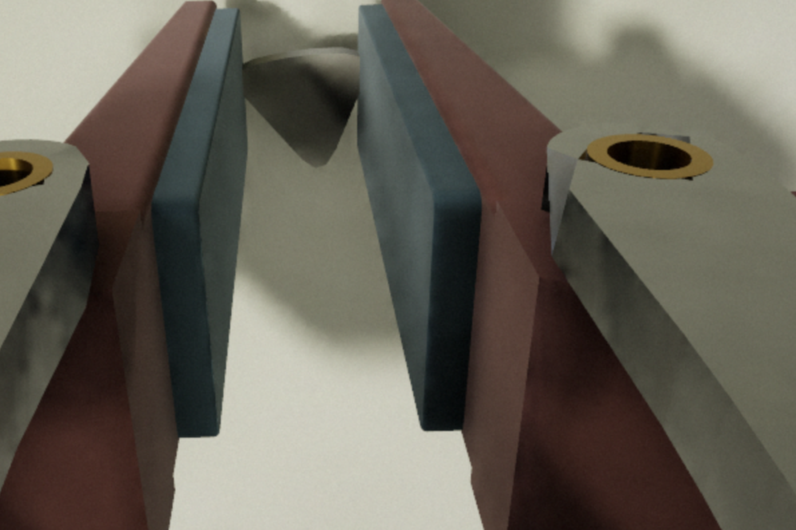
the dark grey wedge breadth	13 mm
